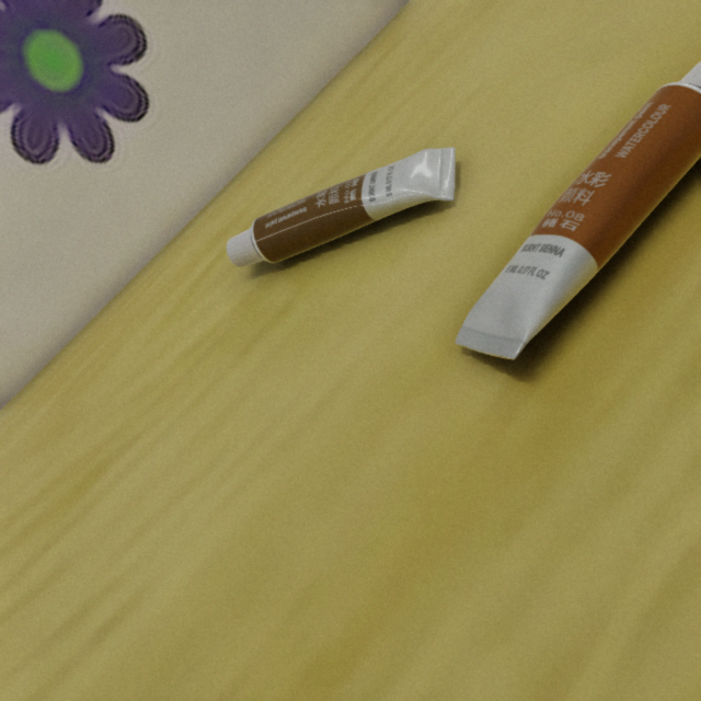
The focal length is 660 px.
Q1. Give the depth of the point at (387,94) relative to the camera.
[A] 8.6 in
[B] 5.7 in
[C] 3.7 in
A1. A

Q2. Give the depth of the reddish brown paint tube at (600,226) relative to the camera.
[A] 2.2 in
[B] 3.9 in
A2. B

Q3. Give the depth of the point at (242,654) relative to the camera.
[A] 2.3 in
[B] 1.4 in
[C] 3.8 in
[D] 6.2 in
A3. C

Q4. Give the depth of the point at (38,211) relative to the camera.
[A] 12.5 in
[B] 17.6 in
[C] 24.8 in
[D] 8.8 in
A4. D

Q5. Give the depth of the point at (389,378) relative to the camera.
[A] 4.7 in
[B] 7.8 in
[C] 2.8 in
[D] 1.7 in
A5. A

